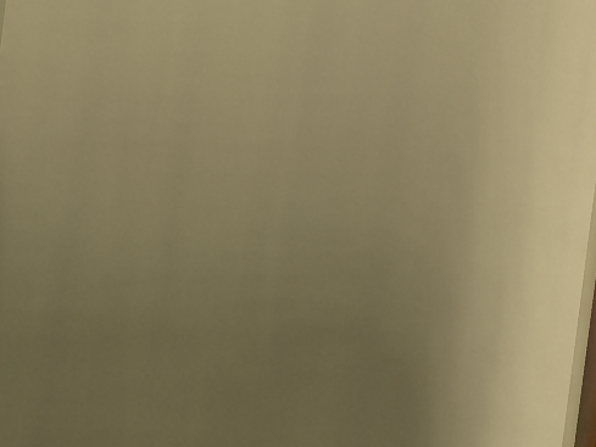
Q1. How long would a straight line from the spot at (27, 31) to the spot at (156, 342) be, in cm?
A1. 2.9 cm

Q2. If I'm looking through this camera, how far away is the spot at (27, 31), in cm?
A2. 8.9 cm.

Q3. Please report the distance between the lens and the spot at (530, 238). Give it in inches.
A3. It's about 3.5 in away.

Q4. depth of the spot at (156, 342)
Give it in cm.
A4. About 8.9 cm.

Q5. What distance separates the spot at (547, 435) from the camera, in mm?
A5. It's roughly 89 mm from the lens.

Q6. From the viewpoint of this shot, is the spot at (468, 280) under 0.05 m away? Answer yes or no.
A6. No.

